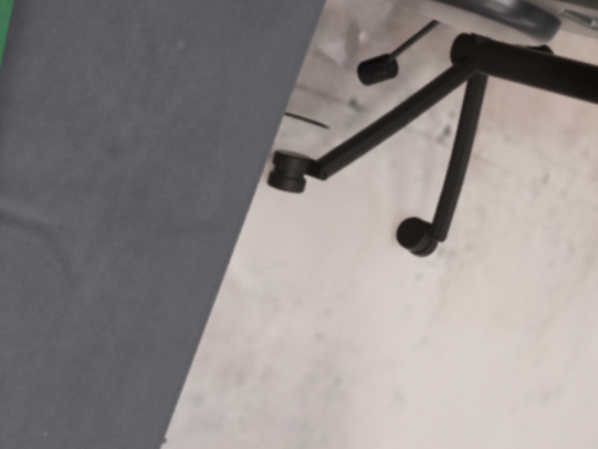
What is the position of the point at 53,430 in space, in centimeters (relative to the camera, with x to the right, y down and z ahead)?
(-6.0, 5.0, 31.8)

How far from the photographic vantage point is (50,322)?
30.6cm

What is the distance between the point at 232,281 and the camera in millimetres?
1848

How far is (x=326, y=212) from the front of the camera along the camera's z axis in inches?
77.53

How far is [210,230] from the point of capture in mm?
340

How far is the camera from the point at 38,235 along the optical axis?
0.967 feet

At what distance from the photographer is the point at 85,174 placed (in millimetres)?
300

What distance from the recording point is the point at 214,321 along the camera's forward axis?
1.84 metres

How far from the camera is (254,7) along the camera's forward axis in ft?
1.07

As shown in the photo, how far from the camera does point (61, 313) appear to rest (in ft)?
1.01

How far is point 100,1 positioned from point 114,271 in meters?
0.07

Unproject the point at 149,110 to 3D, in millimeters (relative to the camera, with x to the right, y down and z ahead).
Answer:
(-36, -27, 310)

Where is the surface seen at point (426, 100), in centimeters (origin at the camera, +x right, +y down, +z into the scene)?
(17.9, -17.6, 186.2)
